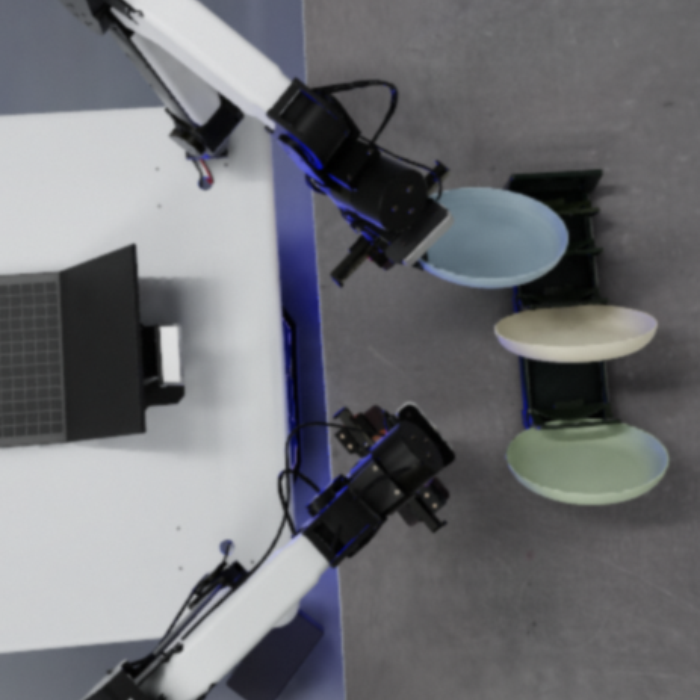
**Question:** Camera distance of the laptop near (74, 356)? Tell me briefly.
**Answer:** 1.25 metres from the camera.

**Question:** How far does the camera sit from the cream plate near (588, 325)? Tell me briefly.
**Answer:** 1.27 metres or so.

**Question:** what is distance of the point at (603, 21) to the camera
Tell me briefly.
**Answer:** 1.34 metres from the camera.

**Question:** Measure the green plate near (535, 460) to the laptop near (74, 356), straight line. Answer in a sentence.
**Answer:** It's about 0.59 metres.

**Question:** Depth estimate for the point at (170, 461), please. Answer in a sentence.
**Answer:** The camera is 1.28 metres from the point at (170, 461).

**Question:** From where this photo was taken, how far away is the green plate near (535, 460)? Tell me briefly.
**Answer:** 1.23 metres or so.

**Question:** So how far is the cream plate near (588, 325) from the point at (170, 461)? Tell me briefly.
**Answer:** About 0.57 metres, straight-line.

